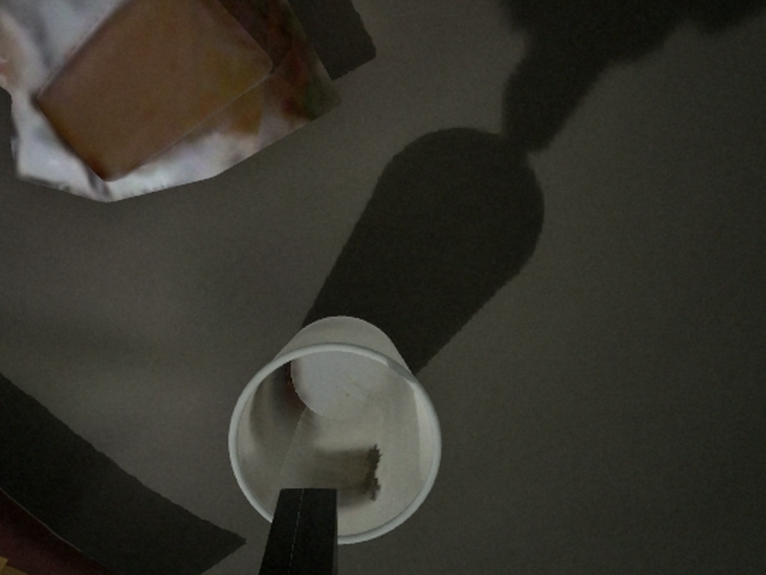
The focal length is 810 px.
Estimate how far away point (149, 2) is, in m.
0.215
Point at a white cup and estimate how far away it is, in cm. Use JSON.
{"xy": [324, 375], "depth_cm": 26.3}
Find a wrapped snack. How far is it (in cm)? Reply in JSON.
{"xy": [80, 29], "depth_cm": 22.2}
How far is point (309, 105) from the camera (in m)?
0.227
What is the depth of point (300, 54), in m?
0.224
